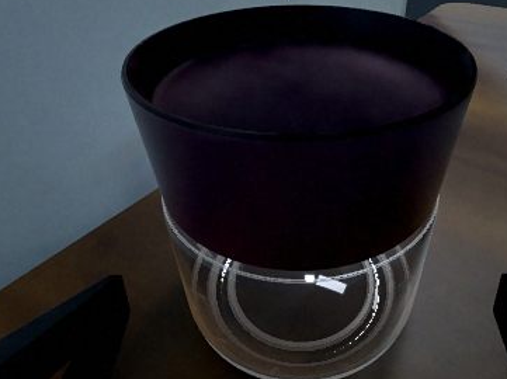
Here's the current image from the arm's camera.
Estimate the purple lid near 263,163's real width, not how big it looks in the image. Round it. Tell me briefly.
Answer: Maybe 0.07 m.
Determine the distance from the purple lid near 263,163 to the clear jar near 275,323. Round it. Tell me briefly.
Answer: About 0.05 m apart.
The clear jar near 275,323 or the purple lid near 263,163: which one is nearer the camera? Tell me briefly.
Answer: Going with the purple lid.
